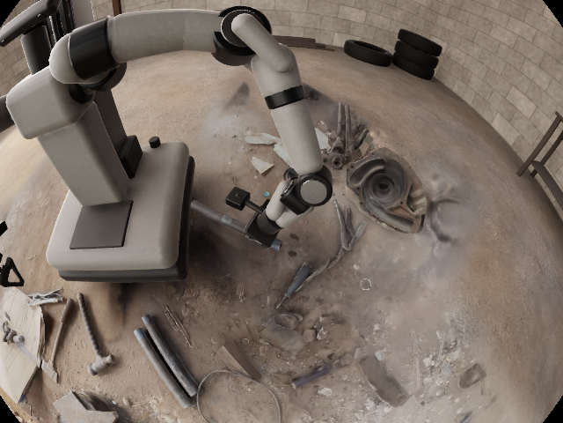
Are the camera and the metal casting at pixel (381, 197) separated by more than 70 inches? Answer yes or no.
No.
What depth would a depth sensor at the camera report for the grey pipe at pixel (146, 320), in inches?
21.5
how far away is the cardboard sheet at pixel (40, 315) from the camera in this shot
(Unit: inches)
17.3
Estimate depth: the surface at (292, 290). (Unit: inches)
26.0
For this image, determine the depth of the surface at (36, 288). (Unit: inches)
20.5
